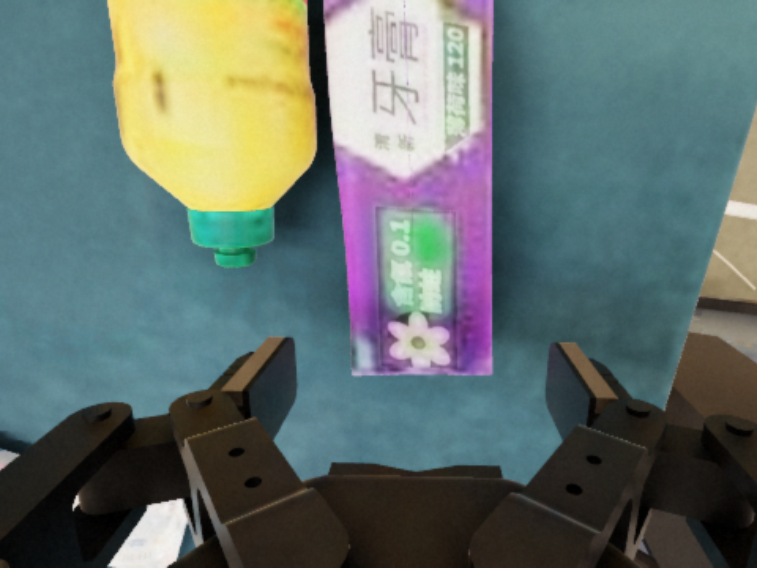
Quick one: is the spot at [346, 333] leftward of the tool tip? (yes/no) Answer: yes
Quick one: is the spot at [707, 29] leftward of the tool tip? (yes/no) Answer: no
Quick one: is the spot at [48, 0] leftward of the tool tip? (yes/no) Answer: yes
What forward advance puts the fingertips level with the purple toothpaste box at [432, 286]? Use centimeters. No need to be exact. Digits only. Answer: 2
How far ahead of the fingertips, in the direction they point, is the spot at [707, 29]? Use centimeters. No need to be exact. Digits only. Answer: 6
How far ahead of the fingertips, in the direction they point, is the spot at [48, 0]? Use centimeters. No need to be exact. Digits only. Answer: 6
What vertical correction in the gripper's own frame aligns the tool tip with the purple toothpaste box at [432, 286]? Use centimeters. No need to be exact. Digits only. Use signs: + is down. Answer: -2
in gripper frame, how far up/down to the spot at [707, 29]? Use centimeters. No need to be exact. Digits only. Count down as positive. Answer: -11
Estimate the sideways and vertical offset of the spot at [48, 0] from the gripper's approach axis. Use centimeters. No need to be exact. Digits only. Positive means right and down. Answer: -14, -12
